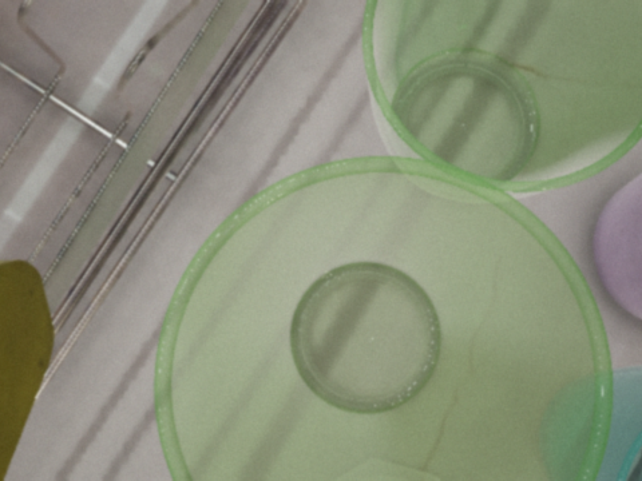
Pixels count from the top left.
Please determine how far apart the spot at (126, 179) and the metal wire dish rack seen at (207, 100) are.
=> 0.037 m.
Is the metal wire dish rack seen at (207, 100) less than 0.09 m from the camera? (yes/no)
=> No.
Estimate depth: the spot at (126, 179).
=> 0.153 m.
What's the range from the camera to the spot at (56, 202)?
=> 0.264 m.
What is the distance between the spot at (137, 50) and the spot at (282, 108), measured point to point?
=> 0.066 m.
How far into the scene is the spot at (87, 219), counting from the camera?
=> 0.145 m.
